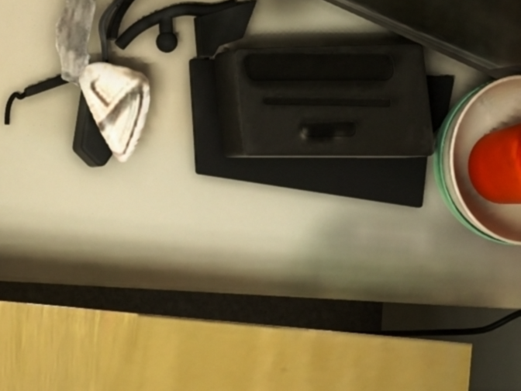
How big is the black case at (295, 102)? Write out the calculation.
True size ~ 18.8 cm
Edges: (218, 105), (429, 99)
Apparent size = sqrt((429 - 218)**2 + (105 - 99)**2) = 211 px
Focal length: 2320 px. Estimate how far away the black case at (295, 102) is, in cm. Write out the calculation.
Depth = focal length * true size / apparent size = 2320 * 18.8 / 211 = 206.7 cm
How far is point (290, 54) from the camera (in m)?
2.006
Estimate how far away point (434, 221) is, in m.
2.114
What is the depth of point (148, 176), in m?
2.018
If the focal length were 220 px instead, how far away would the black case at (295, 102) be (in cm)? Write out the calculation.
Depth = focal length * true size / apparent size = 220 * 18.8 / 211 = 19.6 cm
